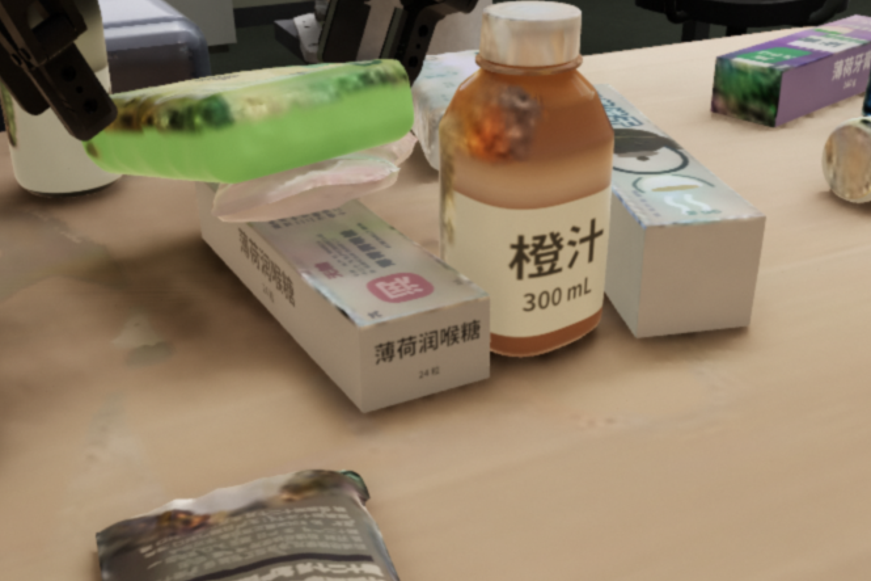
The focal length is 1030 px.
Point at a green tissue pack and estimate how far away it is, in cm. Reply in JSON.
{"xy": [360, 102], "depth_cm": 46.9}
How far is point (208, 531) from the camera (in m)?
0.326
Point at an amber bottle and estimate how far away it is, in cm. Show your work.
Position in the image: (555, 234)
Edges: (526, 67), (526, 356)
Span in the image = 356 - 67 = 289 px
Physical span ~ 12.1 cm
Depth = focal length * physical span / span in the image = 1030 * 12.1 / 289 = 43.1 cm
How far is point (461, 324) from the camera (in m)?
0.422
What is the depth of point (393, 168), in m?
0.466
